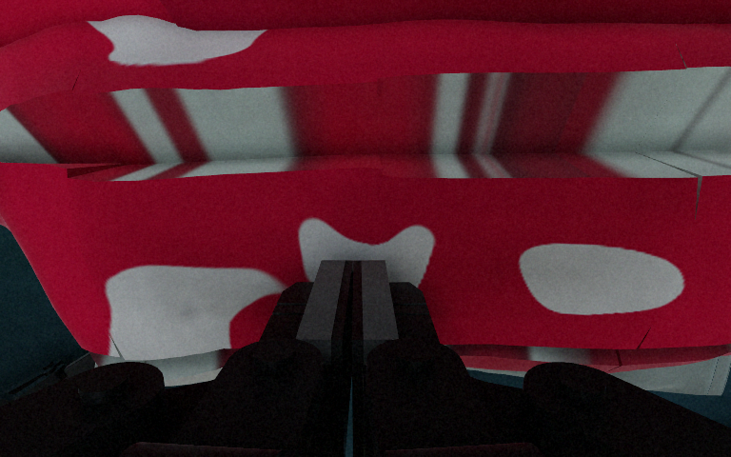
<question>How far must you still advance to be level with point (126,55), in cm?</question>
<answer>Looks like 2.2 cm.</answer>
<question>How far should I advance the hand so its fingertips are level with point (178,134), in cm?</question>
<answer>2.2 cm forward.</answer>
<question>Measured only along the gripper's pointing direction, how far away from the fingertips is point (234,289), in cm?</question>
<answer>0.8 cm.</answer>
<question>Please state the horizontal and vertical adjustment that aligns the gripper's axis with point (234,289). I need it in cm.</question>
<answer>Move 2.7 cm left and 0.2 cm up.</answer>
<question>In the wrist camera, up or down from the end effector centerline, how far is point (126,55), in cm?</question>
<answer>It's 5.3 cm up.</answer>
<question>Which way should I jog the tool to line it up with point (126,55), left or right?</question>
<answer>Pretty sure it's left.</answer>
<question>Which way is point (178,134), left or right of the gripper jaws?</question>
<answer>I'm going with left.</answer>
